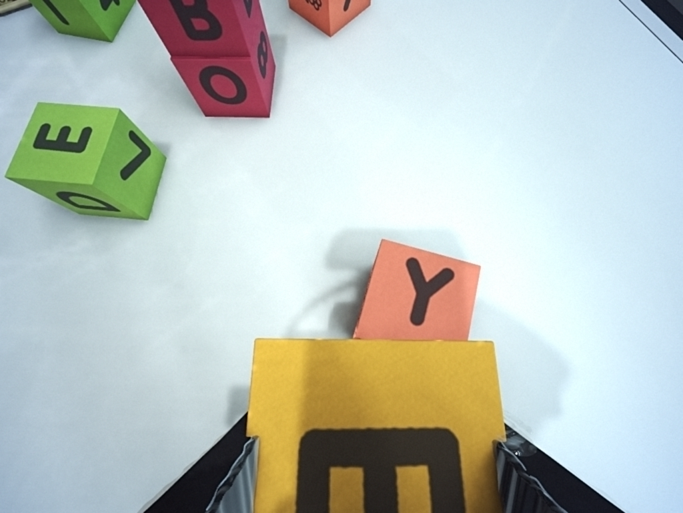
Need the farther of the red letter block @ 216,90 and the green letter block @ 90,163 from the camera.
The red letter block
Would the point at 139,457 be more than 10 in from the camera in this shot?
Nope
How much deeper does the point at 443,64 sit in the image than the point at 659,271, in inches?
1.9 in
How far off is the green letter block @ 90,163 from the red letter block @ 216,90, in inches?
3.6 in
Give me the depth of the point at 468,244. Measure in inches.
8.0 in
